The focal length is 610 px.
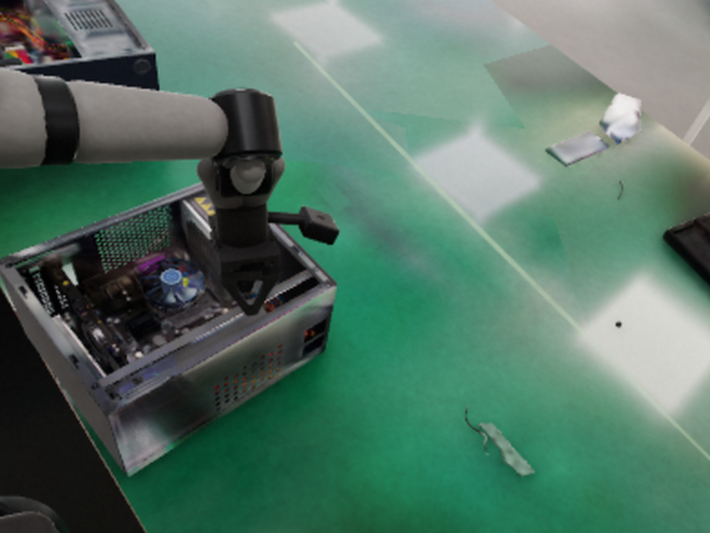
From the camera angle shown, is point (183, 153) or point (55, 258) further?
point (55, 258)

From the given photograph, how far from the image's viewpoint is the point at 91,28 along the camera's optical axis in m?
1.239

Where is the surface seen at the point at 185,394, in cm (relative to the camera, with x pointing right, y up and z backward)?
(-21.7, -16.7, -80.9)

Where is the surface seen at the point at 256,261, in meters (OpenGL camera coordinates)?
(-0.106, 0.004, -0.683)

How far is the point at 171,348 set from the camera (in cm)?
79.1

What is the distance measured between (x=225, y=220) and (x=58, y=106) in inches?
9.30

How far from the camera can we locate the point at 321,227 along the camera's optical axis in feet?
2.363

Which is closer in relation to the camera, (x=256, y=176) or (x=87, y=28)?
(x=256, y=176)

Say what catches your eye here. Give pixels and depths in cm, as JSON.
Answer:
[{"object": "white rag", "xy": [625, 113], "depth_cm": 162.9}, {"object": "open computer case", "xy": [113, 376], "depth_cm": 75.6}]

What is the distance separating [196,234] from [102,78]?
16.47 inches

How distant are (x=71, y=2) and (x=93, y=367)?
845 mm

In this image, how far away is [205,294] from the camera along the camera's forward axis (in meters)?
1.033

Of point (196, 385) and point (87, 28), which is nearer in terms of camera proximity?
point (196, 385)

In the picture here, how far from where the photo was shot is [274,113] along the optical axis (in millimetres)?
578

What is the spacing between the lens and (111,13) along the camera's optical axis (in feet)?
4.221

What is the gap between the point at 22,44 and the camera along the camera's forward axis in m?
1.434

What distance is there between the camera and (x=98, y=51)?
1.192m

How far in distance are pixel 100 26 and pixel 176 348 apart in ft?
2.520
